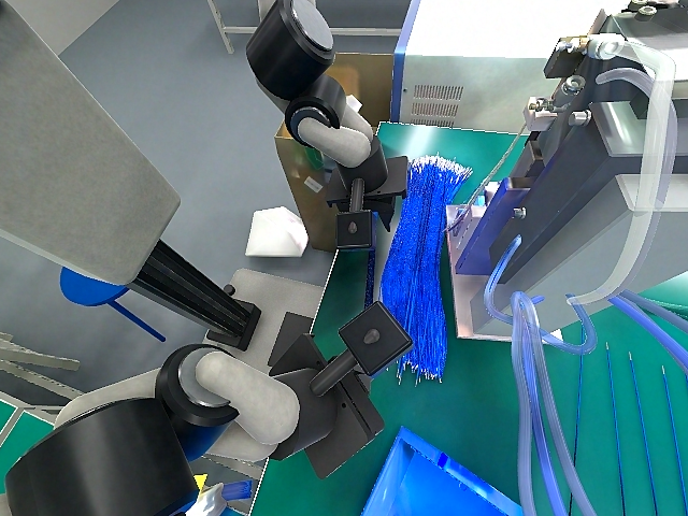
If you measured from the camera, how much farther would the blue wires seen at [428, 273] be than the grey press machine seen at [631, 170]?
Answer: Close to 268 mm.
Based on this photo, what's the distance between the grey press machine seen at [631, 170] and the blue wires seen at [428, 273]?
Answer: That's roughly 279 mm.
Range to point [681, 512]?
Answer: Roughly 320 mm from the viewpoint.
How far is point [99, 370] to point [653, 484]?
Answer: I'd say 1698 mm.
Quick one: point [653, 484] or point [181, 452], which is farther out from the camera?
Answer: Point [653, 484], it's more distant.
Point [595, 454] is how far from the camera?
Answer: Depth: 346 mm.
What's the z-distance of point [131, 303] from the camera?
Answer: About 1392 mm from the camera.
